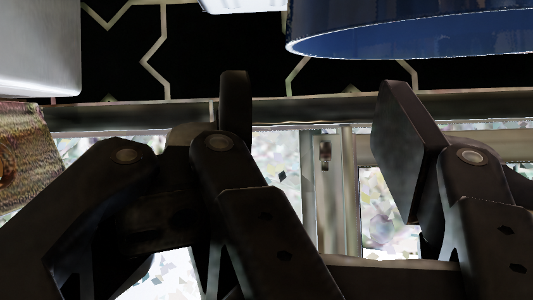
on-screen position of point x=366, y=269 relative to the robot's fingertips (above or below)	Below
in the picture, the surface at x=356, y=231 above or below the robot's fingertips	Below
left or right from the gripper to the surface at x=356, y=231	Right
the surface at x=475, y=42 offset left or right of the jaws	6.9 centimeters right
